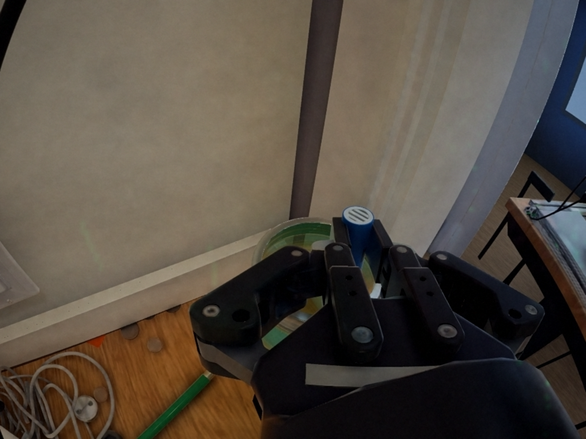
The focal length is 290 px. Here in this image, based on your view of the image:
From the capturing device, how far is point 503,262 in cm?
139.3

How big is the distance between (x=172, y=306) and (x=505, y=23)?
42.3 cm

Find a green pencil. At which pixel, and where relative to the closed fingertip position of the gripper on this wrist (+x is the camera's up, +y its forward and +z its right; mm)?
(165, 418), offset (-186, 46, -161)

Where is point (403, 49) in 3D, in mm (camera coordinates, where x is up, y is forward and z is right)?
(93, 131, 60)

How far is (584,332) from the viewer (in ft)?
1.110

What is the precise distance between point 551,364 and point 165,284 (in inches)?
66.79

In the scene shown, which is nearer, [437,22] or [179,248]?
[437,22]

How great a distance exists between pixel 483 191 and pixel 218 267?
1147mm

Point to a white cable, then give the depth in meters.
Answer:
(67, 400), 0.184 meters

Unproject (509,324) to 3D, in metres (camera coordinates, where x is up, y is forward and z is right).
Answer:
(-0.036, 0.076, 0.075)

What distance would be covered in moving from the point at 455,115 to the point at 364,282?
0.482ft

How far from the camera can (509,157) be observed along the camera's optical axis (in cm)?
87.9

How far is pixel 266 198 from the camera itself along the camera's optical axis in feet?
1.025

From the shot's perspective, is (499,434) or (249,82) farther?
(249,82)

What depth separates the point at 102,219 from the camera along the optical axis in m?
0.215

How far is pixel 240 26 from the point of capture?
0.177 m

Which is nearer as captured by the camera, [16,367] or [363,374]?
[363,374]

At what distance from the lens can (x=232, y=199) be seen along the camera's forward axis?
287 mm

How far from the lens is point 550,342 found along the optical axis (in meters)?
0.442

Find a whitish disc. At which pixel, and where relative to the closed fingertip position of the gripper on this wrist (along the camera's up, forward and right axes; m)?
(90, 411), offset (-0.194, 0.034, -0.250)
